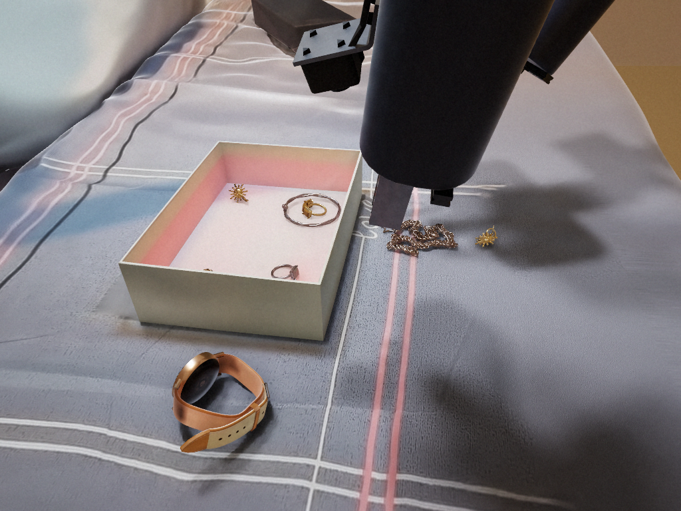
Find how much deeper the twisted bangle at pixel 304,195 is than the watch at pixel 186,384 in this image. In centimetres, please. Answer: 19.6 centimeters
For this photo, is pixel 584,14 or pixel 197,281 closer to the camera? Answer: pixel 584,14
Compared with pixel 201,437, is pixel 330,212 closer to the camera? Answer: no
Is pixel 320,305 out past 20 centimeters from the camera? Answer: yes
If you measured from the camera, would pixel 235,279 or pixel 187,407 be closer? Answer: pixel 187,407
